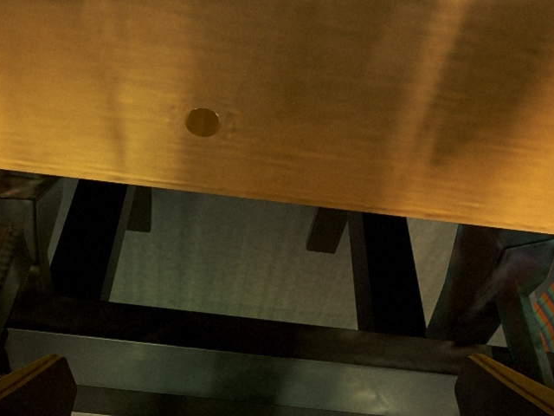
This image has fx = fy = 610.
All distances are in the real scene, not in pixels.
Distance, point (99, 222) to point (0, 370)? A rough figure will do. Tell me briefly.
Best guess: 57 centimetres.

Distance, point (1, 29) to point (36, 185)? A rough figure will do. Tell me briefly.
Best guess: 15 centimetres.

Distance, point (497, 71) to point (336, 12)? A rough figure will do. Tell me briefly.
Best guess: 4 centimetres.

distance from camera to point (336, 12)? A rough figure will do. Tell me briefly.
About 12 centimetres from the camera.

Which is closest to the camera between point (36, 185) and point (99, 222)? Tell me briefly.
That's point (36, 185).

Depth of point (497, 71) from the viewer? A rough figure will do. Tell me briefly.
Roughly 13 centimetres from the viewpoint.

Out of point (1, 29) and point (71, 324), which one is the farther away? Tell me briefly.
My answer is point (71, 324).

